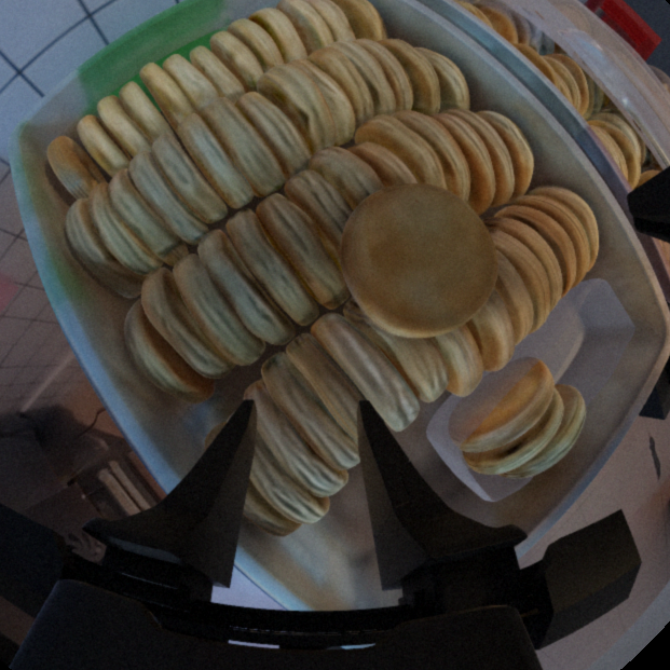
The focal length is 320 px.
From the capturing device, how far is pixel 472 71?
8.36 inches

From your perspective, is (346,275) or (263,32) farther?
(263,32)

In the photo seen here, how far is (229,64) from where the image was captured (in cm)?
22.3

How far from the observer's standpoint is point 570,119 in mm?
205

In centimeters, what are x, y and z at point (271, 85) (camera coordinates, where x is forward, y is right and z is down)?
(19.7, -4.8, -19.5)

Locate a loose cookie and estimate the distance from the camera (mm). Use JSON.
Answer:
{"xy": [433, 235], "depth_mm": 177}

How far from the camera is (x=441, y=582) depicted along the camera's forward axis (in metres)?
0.059

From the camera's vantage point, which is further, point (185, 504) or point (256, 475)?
point (256, 475)

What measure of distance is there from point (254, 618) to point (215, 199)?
244mm

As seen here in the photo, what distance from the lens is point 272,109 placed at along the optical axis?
20.0 centimetres

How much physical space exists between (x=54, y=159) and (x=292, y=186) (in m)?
0.224

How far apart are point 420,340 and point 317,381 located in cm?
6.6

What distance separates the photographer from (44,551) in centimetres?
4.2

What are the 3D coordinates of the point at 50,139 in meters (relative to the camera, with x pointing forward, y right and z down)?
(0.197, -0.297, -0.200)

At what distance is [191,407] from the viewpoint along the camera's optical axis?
0.237 meters

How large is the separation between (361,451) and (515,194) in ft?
0.915

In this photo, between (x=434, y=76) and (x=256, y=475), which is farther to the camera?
(x=434, y=76)

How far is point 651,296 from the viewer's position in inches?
7.95
